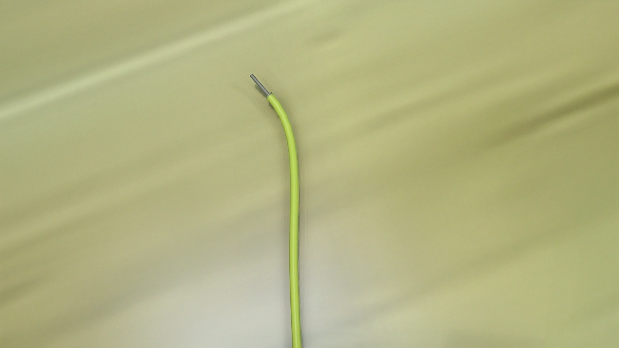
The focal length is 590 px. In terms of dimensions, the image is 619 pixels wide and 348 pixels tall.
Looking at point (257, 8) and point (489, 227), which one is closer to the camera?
point (489, 227)

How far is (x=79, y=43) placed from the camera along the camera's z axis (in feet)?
0.54

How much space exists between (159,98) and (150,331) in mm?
60

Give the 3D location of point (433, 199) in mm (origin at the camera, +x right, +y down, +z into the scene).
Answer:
(31, 6, 146)

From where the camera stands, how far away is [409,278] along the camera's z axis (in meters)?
0.14

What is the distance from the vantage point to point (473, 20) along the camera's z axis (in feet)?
0.54

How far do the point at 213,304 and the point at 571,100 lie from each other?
105mm

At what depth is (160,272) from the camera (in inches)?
5.57

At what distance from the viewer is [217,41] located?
0.535ft

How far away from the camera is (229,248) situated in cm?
14.3

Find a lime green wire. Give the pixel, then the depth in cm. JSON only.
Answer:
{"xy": [293, 171], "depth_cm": 14.6}

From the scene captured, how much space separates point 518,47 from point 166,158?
99 millimetres

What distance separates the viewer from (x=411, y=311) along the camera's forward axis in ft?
0.45

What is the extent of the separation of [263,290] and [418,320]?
37 mm

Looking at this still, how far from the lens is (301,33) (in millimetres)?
163

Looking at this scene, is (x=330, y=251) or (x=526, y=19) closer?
(x=330, y=251)

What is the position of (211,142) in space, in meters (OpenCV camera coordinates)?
(-0.025, -0.008, 0.153)
